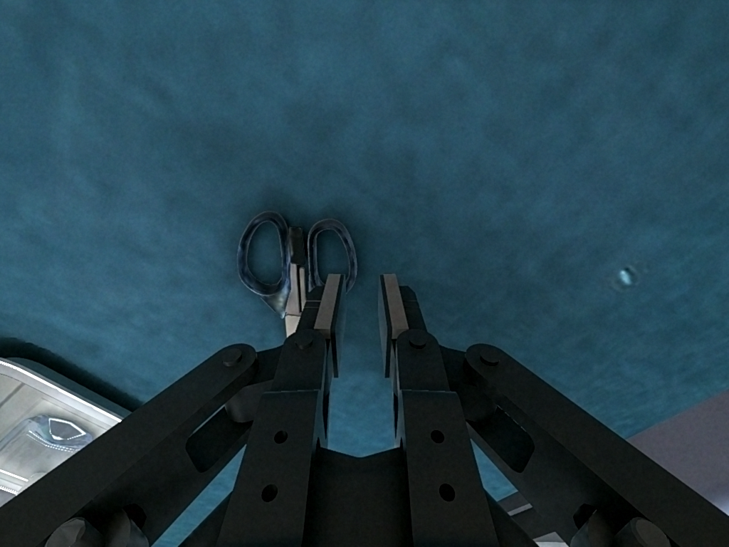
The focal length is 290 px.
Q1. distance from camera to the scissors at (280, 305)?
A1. Close to 168 millimeters.

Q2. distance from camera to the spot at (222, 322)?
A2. Close to 185 millimeters.

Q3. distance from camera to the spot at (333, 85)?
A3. Close to 121 millimeters.

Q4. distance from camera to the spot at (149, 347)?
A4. Close to 196 millimeters.

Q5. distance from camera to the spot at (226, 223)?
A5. Close to 152 millimeters.

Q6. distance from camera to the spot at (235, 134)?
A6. Close to 130 millimeters.

